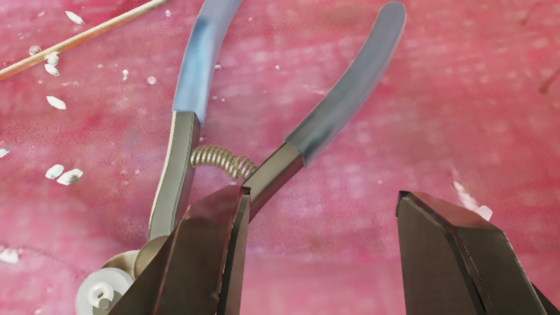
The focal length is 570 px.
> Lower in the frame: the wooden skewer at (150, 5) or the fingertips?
the fingertips
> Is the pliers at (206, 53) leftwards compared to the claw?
yep
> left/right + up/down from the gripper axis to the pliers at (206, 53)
left 46 mm, down 20 mm
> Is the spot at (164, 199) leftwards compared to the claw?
yep
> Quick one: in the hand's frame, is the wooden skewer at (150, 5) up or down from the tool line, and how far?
down 11 mm
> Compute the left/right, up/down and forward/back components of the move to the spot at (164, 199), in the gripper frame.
left 55 mm, down 56 mm, forward 79 mm
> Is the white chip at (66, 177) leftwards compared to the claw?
yep
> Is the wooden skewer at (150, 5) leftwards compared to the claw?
yep
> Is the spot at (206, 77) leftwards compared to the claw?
yep
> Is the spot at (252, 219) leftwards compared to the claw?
yep
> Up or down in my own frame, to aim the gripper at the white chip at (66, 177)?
down
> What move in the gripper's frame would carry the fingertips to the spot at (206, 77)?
left 45 mm, down 27 mm, forward 127 mm
